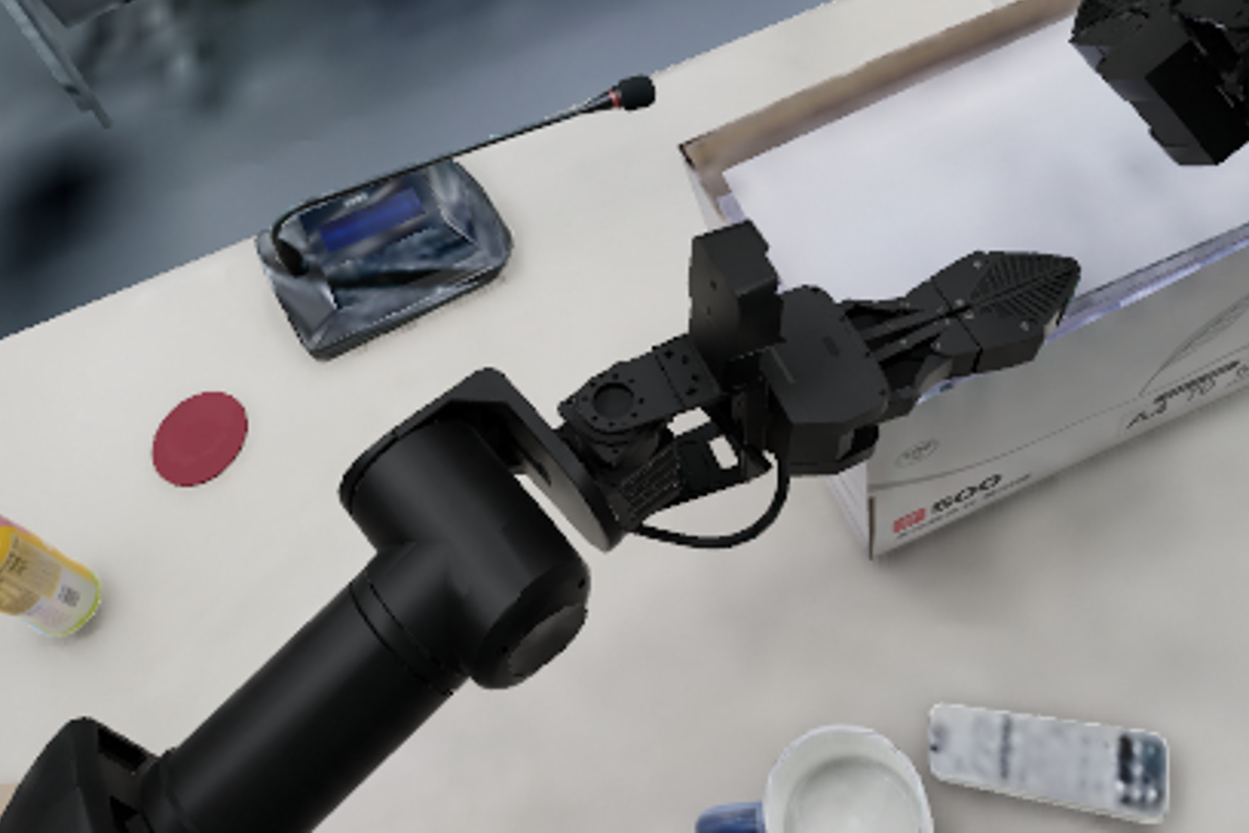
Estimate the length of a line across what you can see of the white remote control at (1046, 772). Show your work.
Real size ≈ 4.9 cm
Opposite edges: (1043, 802), (1054, 720)
Size in pixels = √((1054 − 1043)² + (802 − 720)²) = 83 px
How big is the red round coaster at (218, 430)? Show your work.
Real size ≈ 9.1 cm
Opposite edges: (160, 477), (238, 400)
Size in pixels = √((238 − 160)² + (477 − 400)²) = 110 px
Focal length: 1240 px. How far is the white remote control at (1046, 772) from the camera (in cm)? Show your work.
Depth = focal length × real size ÷ size in pixels = 1240 × 4.9 ÷ 83 = 73.2 cm
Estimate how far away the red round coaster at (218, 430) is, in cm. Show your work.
Depth = focal length × real size ÷ size in pixels = 1240 × 9.1 ÷ 110 = 102.6 cm
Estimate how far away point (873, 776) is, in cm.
79.9
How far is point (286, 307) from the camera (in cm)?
109.8
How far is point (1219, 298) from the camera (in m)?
0.739
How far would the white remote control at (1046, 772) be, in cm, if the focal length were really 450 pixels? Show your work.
Depth = focal length × real size ÷ size in pixels = 450 × 4.9 ÷ 83 = 26.6 cm
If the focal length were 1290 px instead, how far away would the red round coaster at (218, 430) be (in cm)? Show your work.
Depth = focal length × real size ÷ size in pixels = 1290 × 9.1 ÷ 110 = 106.7 cm
